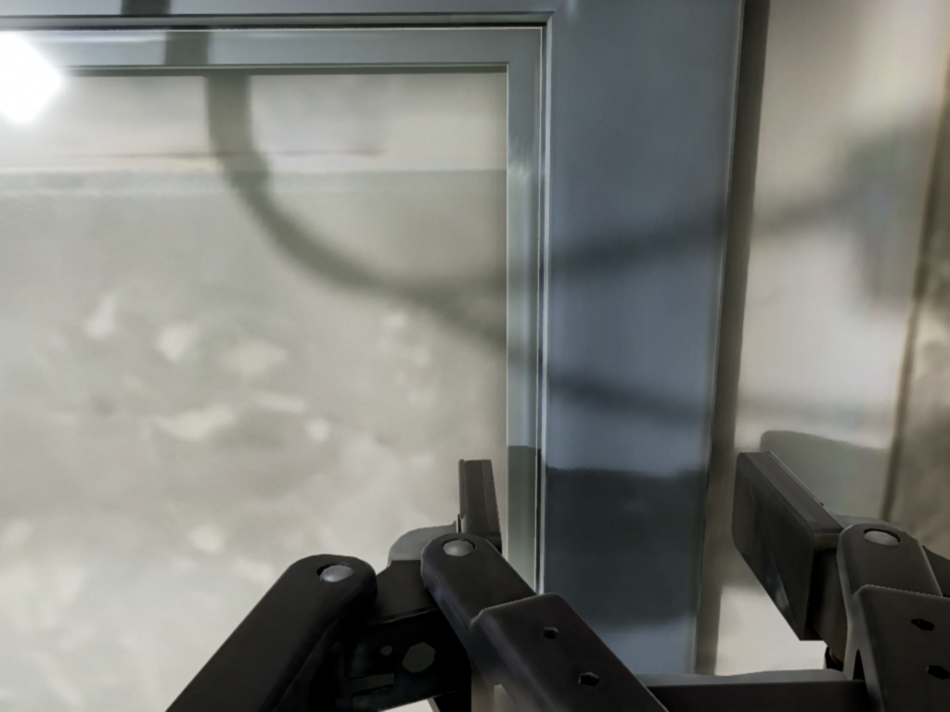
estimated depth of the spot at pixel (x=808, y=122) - 16.4 cm.
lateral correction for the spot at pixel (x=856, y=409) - Right.
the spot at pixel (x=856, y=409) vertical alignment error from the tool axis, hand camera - Up 1.3 cm.
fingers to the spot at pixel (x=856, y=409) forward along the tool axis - 1.6 cm.
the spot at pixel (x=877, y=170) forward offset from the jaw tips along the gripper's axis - 1.6 cm.
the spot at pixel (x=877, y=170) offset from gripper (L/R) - Right 5.9 cm.
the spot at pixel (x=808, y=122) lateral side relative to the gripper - Right.
